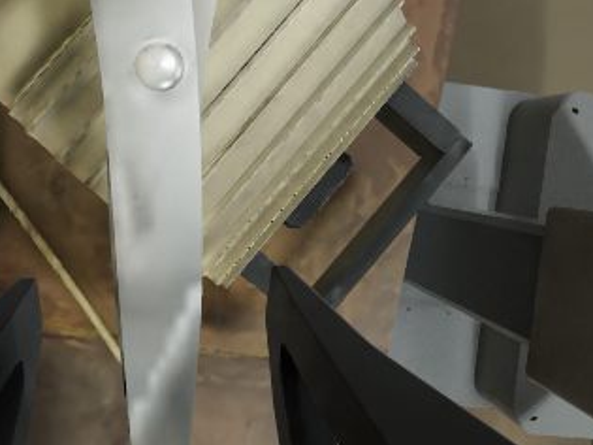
1. camera distance: the spot at x=379, y=355 less than the spot at x=160, y=327?
Yes.
2. Tell me which of the spot at x=524, y=417 and the spot at x=339, y=83 sits nearer to the lens. Answer in a sentence.
The spot at x=339, y=83 is nearer.
3. Let me know how far beyond the spot at x=196, y=427 the spot at x=462, y=6 sits along the viewing direction. Answer in inches. Tell me briefly.
Around 33.7 inches, I think.
4. Estimate depth: the spot at x=224, y=117. Answer in inches. Answer in a sentence.
It's roughly 7.1 inches from the lens.
